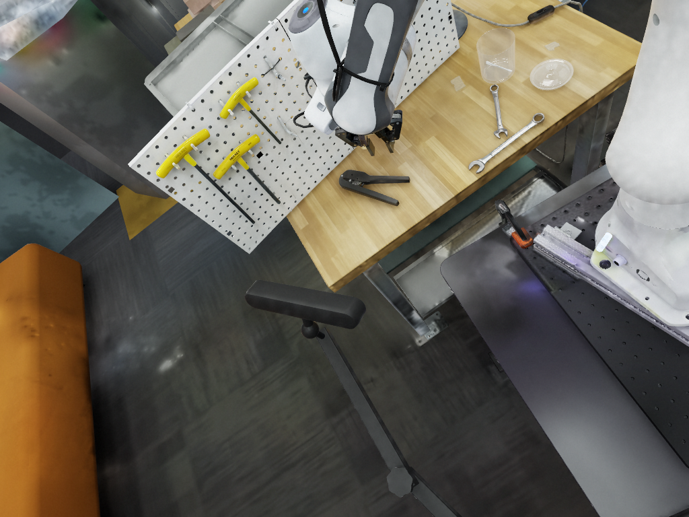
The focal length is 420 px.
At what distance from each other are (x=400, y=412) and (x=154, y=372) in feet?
4.099

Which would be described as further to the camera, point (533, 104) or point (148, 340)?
point (148, 340)

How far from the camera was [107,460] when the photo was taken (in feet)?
6.429

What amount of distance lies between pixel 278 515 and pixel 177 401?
712 millimetres

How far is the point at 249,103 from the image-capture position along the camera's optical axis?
2.925ft

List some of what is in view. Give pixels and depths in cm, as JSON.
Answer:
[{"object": "clear jar lid", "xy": [553, 79], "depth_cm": 98.9}, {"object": "silver wrench", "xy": [477, 162], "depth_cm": 98.5}, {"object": "clear plastic cup", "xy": [503, 42], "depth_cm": 103.7}, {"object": "black pliers", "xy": [356, 179], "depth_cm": 109.0}]

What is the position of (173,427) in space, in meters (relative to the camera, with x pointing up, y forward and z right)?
(-0.759, 1.897, -0.771)

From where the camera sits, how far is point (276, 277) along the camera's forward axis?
201.6 cm

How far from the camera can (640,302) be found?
0.661 meters

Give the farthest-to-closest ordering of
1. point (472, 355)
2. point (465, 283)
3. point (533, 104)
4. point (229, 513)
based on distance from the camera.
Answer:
point (229, 513) → point (472, 355) → point (533, 104) → point (465, 283)

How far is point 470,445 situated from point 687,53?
1.347 metres

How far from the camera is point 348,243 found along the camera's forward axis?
3.414 feet

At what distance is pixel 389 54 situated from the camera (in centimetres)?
47.7

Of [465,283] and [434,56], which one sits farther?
[434,56]

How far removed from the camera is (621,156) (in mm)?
411

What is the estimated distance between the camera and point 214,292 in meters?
2.125

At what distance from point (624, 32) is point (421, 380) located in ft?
5.683

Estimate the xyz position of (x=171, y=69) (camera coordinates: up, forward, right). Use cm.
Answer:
(42.2, 93.8, -38.6)
